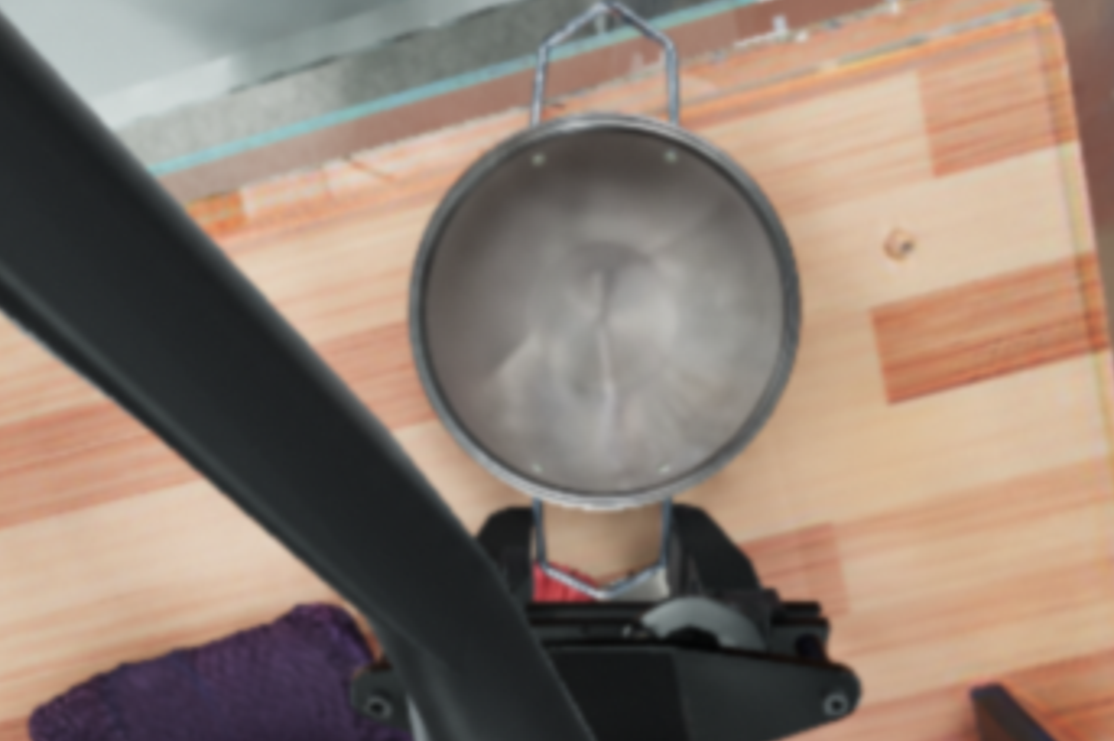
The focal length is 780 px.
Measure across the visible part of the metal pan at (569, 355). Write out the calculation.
Actual size ≈ 10.0 cm
Edges: (435, 415), (766, 195)
Size in pixels = sqrt((766 - 435)^2 + (415 - 195)^2) = 397 px
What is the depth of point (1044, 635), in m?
0.24
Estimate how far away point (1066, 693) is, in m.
0.25
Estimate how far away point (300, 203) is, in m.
0.23
